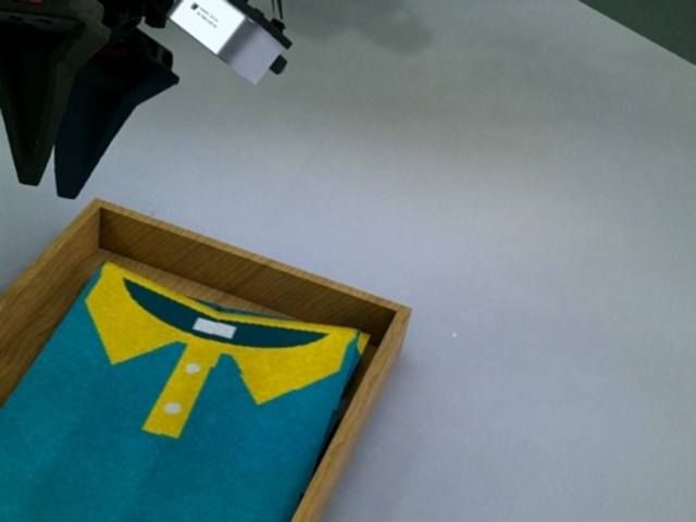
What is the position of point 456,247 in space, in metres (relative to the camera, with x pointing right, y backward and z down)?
(0.082, -0.916, -0.010)

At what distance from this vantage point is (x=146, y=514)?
643 millimetres

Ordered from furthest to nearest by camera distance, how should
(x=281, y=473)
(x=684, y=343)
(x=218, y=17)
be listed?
(x=684, y=343), (x=281, y=473), (x=218, y=17)

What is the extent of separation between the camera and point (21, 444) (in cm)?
66.4

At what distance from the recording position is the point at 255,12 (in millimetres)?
540

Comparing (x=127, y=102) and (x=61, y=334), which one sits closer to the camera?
(x=127, y=102)

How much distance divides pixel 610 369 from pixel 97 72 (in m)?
0.415

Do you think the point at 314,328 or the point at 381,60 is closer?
the point at 314,328

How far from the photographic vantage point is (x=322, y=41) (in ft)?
3.731

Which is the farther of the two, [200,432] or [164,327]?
[164,327]

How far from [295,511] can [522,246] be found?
1.147ft

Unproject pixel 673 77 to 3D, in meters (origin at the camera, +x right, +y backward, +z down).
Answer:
(0.322, -1.201, -0.181)

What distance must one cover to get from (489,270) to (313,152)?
184 millimetres

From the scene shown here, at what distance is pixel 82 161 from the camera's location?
60.0 centimetres

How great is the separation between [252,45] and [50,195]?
0.378 meters

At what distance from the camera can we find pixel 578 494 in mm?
737

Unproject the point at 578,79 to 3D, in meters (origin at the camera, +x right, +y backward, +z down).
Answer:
(0.221, -1.163, -0.174)

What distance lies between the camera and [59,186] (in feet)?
1.972

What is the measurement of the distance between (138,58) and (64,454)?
21.9 centimetres

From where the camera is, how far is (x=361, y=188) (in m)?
0.957

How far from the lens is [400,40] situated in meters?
1.165

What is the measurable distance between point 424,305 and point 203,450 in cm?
23.5

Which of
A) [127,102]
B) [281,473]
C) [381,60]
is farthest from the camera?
[381,60]
